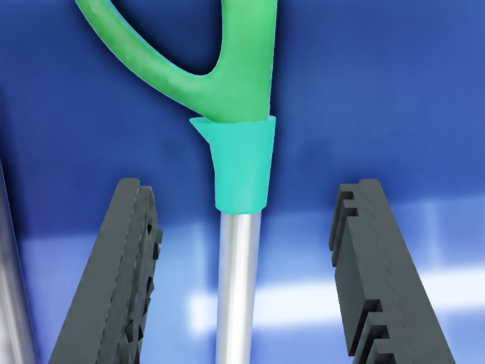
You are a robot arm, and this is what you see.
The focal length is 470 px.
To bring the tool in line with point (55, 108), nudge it left.
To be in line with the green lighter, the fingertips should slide 1 mm right.
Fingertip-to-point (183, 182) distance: 24 mm.
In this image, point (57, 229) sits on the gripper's left.
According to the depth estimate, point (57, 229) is 111 mm from the camera.
